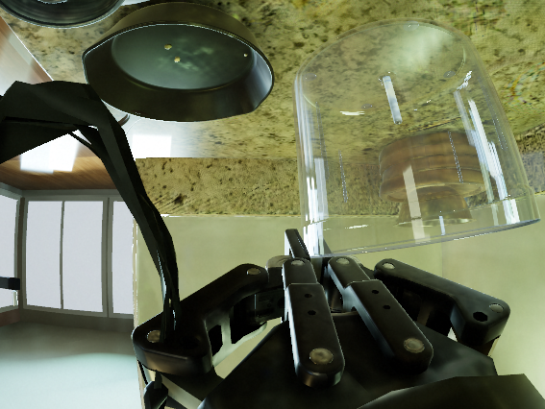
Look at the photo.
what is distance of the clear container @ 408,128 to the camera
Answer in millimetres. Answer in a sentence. It's 111mm away.
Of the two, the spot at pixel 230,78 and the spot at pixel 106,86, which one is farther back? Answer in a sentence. The spot at pixel 230,78 is the more distant one.
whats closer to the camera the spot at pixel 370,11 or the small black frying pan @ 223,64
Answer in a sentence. The spot at pixel 370,11 is closest.
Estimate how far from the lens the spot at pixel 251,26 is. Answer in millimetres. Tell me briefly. Somewhere near 218mm.
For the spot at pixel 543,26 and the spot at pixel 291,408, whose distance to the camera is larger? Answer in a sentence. I think the spot at pixel 543,26.
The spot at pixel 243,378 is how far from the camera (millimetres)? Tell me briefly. Estimated at 70mm.
